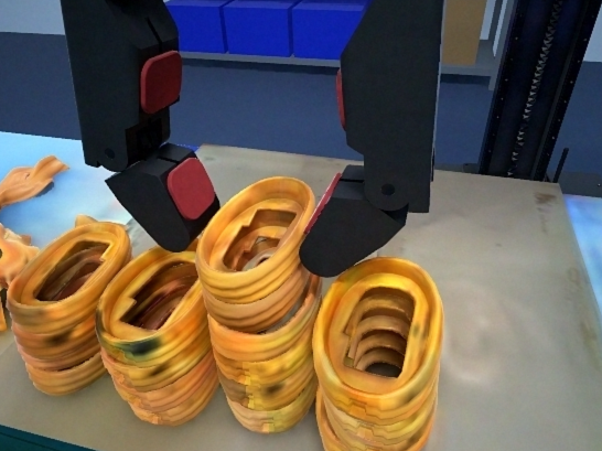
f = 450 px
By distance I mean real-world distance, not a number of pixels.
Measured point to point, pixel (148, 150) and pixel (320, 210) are 10.3 cm apart.
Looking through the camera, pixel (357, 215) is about 21.1 cm away.
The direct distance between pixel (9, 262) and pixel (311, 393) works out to 28.1 cm.
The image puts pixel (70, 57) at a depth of 21.1 cm.
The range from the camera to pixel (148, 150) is 24.8 cm.
